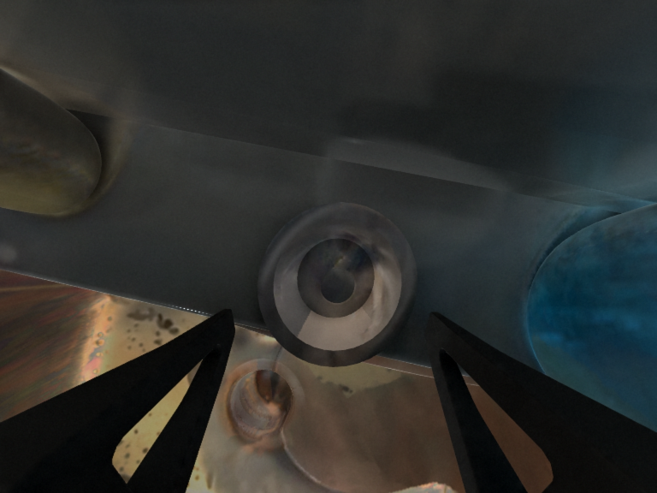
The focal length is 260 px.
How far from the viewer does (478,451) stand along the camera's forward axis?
0.080 meters

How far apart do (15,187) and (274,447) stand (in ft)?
1.079

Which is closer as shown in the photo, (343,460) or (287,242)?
(287,242)

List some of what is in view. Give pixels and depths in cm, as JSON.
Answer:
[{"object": "drain strainer", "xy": [336, 311], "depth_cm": 12.9}]

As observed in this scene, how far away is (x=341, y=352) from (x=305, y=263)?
0.046 m

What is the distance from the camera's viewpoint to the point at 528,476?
20.5 cm

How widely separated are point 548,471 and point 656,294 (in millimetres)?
201

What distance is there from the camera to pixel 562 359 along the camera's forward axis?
10.7 cm

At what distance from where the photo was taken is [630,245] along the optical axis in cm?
9.2

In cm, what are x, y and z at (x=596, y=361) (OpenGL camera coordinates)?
(9.6, -4.1, -9.2)

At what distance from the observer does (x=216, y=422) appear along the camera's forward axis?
0.300 metres

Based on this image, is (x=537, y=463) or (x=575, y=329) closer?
(x=575, y=329)

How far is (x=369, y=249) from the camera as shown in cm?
12.4

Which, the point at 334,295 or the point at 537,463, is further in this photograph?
the point at 537,463

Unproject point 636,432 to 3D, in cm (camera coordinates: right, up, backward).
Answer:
(5.6, -3.4, -4.7)

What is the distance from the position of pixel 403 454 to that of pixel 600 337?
0.278 m

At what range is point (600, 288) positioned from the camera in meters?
0.093

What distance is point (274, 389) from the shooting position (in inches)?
13.27
